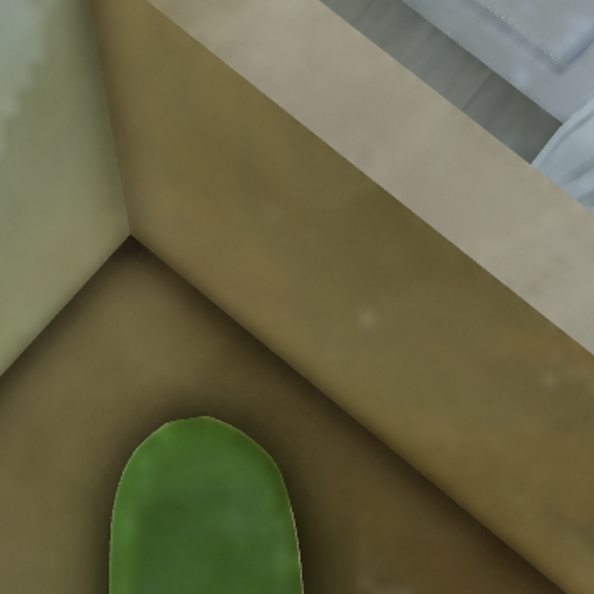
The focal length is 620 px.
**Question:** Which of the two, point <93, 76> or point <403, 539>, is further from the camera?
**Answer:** point <403, 539>

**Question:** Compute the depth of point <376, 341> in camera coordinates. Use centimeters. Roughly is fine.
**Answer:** 9

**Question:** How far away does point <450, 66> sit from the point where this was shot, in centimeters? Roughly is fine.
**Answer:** 108

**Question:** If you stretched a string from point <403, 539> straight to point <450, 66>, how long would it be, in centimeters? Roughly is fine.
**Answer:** 106

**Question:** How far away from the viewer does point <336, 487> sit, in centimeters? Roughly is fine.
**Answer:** 13

